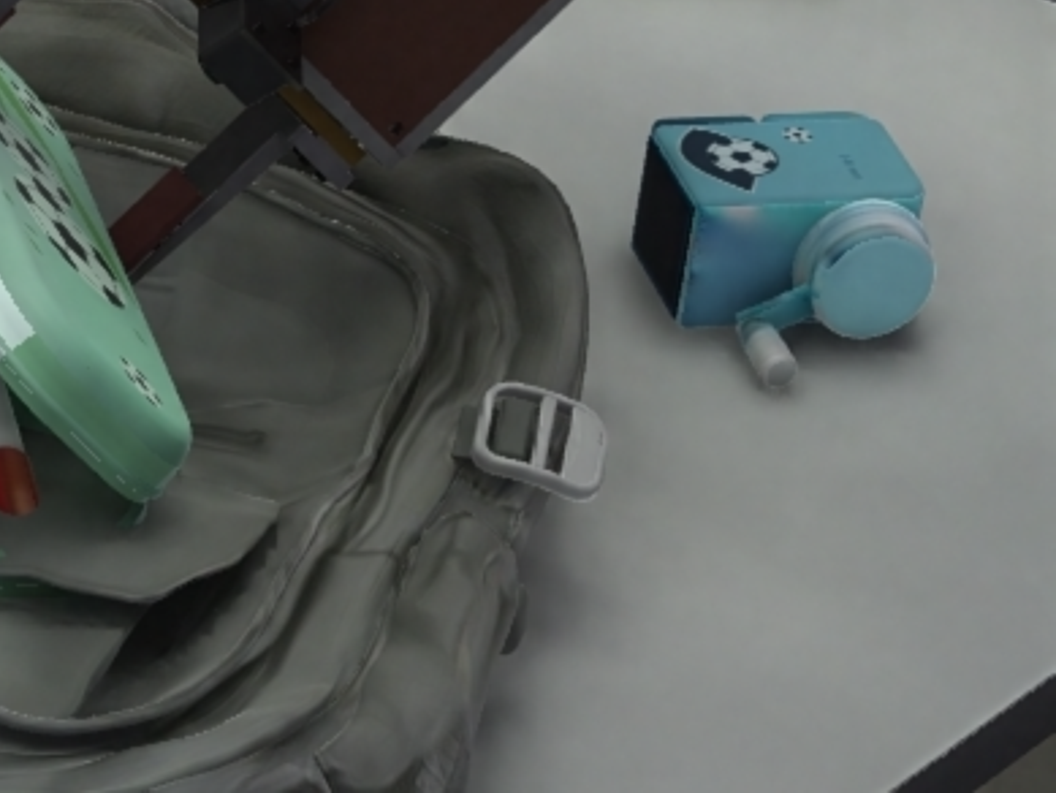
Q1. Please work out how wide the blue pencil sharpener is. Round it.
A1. ~0.1 metres

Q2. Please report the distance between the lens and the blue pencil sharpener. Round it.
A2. ~1.6 metres

